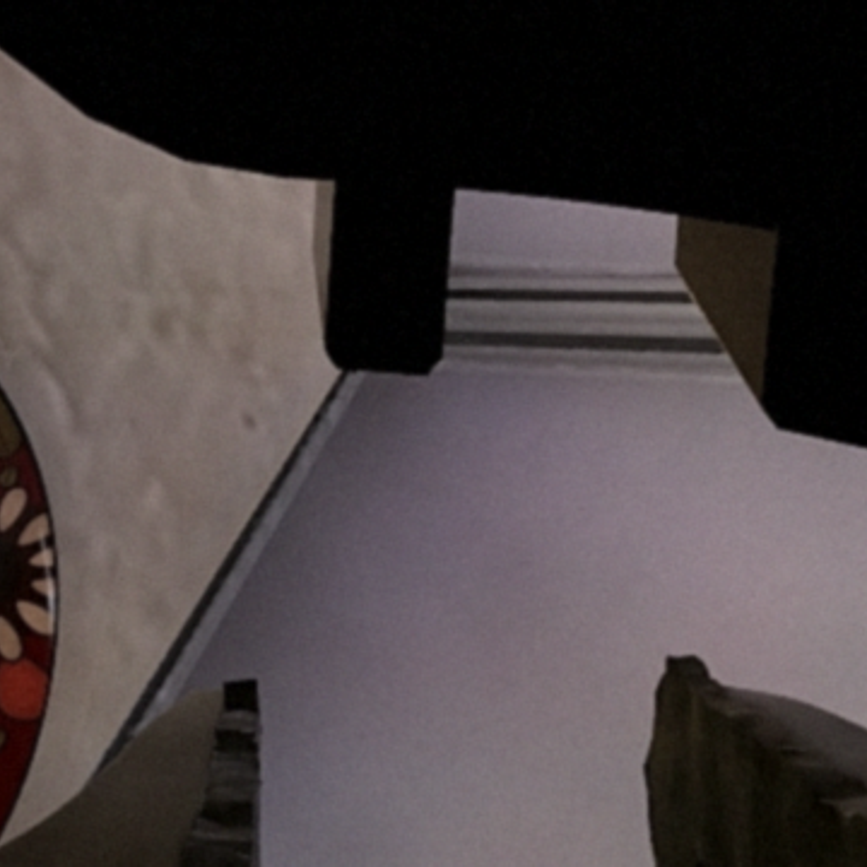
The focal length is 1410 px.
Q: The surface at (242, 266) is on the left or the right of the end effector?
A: left
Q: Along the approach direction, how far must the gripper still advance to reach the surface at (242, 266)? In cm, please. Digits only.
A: 36.7
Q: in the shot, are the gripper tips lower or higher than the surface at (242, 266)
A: lower
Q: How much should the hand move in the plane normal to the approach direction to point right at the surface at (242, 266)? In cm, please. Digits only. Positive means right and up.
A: [-2.5, -6.3]
